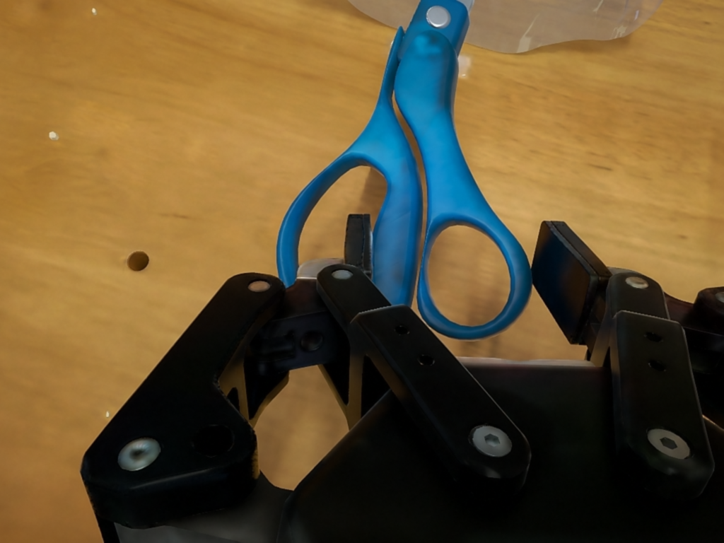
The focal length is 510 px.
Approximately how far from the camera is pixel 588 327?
133 mm

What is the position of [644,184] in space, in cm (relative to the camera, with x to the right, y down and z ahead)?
(13.2, -4.1, 24.1)

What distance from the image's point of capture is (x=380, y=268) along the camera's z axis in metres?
0.159

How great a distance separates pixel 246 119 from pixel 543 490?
0.716ft

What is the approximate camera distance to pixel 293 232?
164 millimetres

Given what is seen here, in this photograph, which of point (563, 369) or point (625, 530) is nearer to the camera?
point (625, 530)

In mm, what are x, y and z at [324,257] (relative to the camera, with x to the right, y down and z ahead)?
(-17, -6, 227)

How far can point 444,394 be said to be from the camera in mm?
79

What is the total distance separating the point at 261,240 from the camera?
0.229 m

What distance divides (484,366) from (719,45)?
27.0 centimetres

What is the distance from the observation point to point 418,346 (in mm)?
89

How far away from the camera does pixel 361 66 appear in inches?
10.09

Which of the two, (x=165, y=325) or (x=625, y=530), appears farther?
(x=165, y=325)

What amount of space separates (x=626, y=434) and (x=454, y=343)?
0.470ft

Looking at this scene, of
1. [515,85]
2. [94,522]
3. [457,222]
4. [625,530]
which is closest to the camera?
[625,530]

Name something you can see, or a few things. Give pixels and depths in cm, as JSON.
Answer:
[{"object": "blue scissors", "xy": [443, 26], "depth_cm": 17.9}]

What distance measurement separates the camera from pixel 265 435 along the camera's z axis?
205 millimetres

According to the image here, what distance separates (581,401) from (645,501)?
2.0 centimetres
